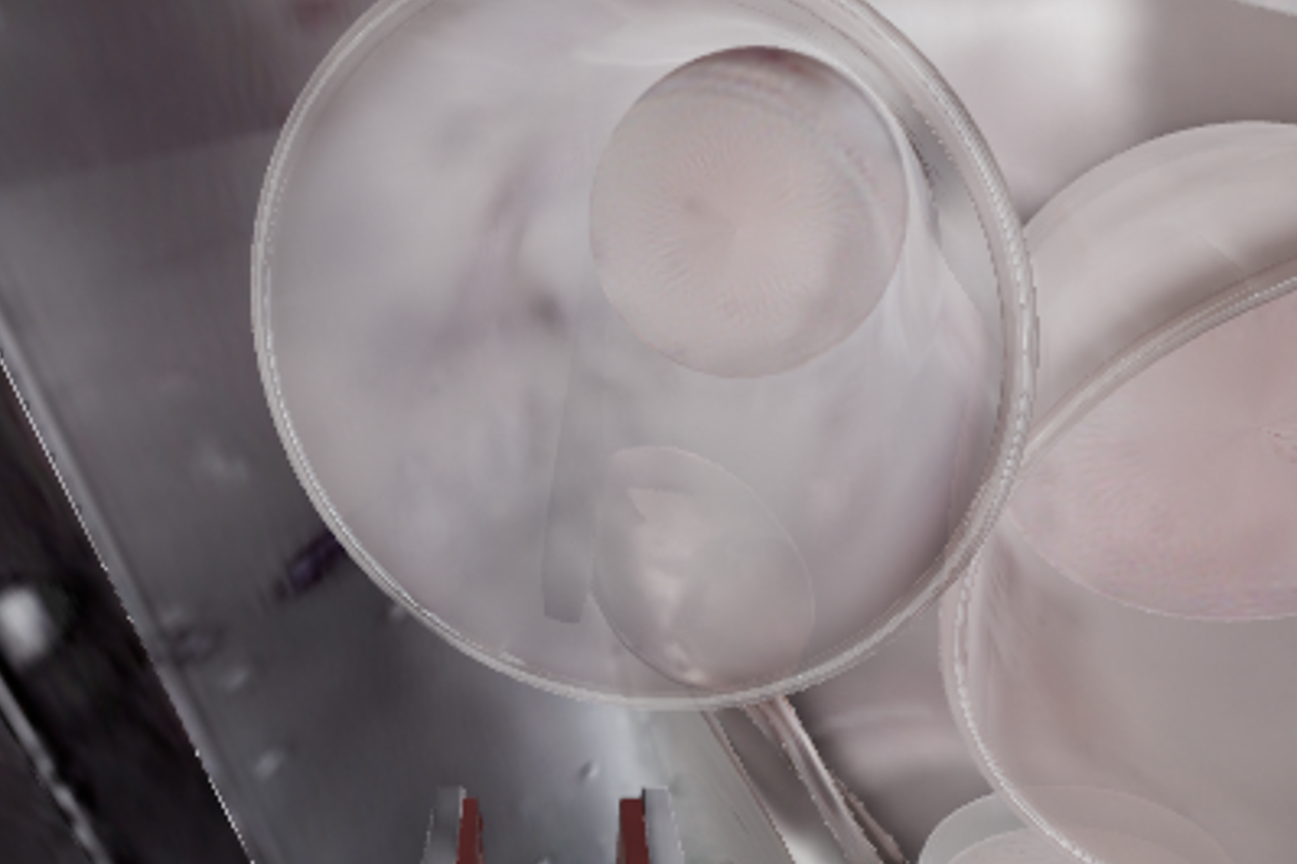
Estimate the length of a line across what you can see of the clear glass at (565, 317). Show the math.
Actual size ≈ 6.9 cm
Opposite edges: (251, 317), (1039, 317)
Size in the image = 1039 − 251 = 788 px
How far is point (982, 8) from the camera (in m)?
0.137
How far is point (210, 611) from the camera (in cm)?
13.1
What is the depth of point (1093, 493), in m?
0.123
